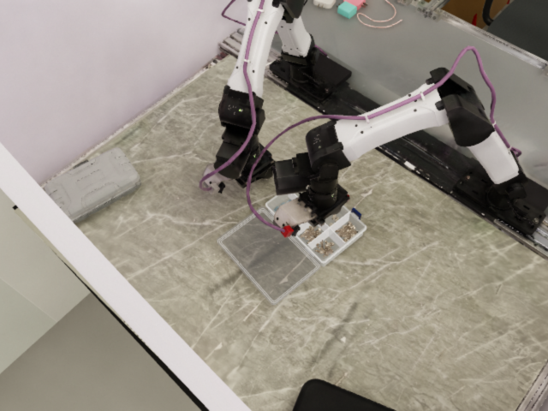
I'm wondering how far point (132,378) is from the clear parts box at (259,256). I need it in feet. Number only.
3.0
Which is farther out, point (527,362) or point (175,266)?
point (175,266)
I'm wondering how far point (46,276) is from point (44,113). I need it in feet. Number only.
2.3
